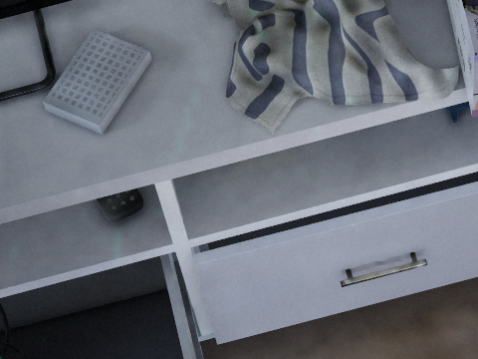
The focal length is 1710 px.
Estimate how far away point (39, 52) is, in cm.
224.4
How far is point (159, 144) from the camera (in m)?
2.16
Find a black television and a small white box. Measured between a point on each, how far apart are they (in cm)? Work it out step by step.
Black television: at (9, 11), depth ≈ 222.0 cm
Small white box: at (74, 97), depth ≈ 217.9 cm
Offset in the image plane ≈ 14.4 cm
Depth offset = 222.0 - 217.9 = 4.1 cm
Total distance = √(offset in the image plane² + depth offset²) = √(14.4² + 4.1²) = 15.0 cm
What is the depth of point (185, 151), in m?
2.15
